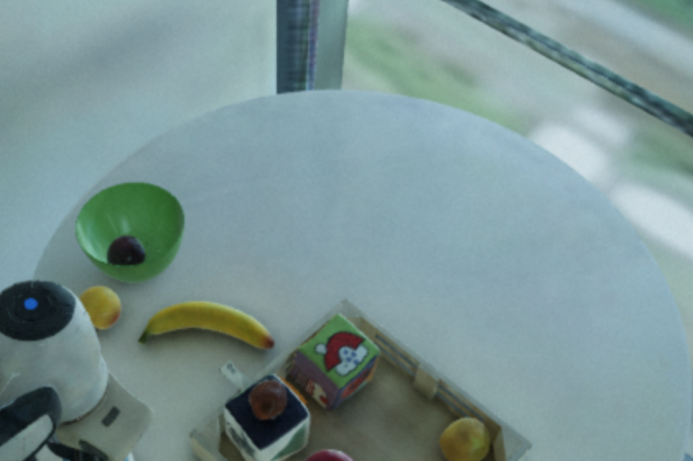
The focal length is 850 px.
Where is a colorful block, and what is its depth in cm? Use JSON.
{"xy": [349, 364], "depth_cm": 104.4}
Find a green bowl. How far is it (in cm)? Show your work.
Position in the image: (99, 224)
Edge pixels: (76, 232), (182, 232)
Size in pixels = 182 - 76 = 106 px
Physical size ≈ 15.0 cm
Depth = focal length * physical size / size in pixels = 850 * 15.0 / 106 = 120.3 cm
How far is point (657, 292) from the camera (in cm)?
120.0
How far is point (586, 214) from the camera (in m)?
1.286
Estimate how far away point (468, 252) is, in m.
1.250
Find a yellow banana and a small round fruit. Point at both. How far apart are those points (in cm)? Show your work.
Yellow banana: pixel (211, 315), depth ≈ 114.9 cm
Small round fruit: pixel (469, 445), depth ≈ 102.3 cm
Gap across the image ≈ 35.0 cm
Depth gap = 114.9 - 102.3 = 12.6 cm
Total distance = sqrt(gap across the image^2 + depth gap^2) = sqrt(35.0^2 + 12.6^2) = 37.2 cm
